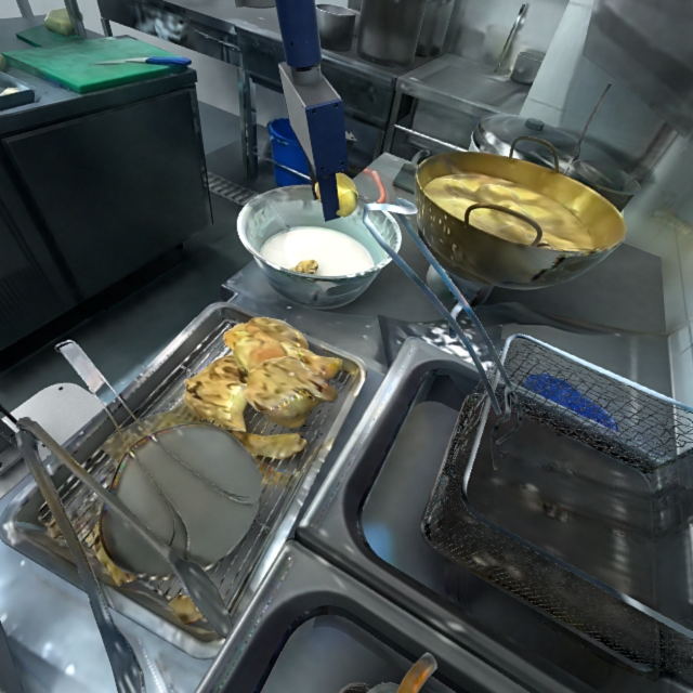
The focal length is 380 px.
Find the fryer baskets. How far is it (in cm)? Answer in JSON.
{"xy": [598, 567], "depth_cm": 33.3}
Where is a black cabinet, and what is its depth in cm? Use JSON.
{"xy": [96, 207], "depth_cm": 134.9}
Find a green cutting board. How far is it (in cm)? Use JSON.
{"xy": [62, 63], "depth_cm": 123.2}
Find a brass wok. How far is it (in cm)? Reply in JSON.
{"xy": [460, 195], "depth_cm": 75.9}
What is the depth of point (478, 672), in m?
0.275
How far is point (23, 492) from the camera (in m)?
0.419
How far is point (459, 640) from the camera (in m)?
0.282
